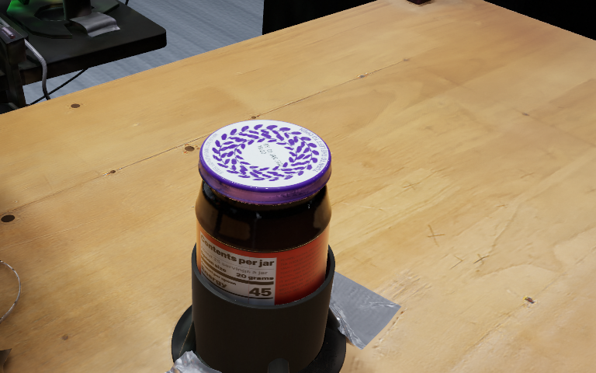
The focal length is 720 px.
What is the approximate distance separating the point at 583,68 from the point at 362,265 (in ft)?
1.432

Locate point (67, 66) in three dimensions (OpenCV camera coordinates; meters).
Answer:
(-0.253, -0.132, 0.797)

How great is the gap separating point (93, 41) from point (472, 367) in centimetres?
59.1

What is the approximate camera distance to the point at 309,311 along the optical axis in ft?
1.257

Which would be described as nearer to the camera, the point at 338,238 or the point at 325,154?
the point at 325,154

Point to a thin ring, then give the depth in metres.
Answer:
(8, 267), 0.479 metres

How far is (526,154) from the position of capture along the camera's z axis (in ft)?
2.090

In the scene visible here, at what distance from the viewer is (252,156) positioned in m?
0.362

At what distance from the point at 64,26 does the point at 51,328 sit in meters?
0.508

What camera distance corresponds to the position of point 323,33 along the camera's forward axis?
33.05 inches

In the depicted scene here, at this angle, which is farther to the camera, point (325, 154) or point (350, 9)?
point (350, 9)

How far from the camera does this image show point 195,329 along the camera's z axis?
16.11 inches

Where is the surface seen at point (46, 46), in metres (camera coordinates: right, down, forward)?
(-0.283, -0.158, 0.814)

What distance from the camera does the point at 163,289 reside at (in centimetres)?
47.3

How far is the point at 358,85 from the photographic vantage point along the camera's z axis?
73.3 cm

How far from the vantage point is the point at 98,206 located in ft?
1.782

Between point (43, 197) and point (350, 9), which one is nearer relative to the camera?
point (43, 197)

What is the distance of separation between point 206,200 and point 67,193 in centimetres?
23.5
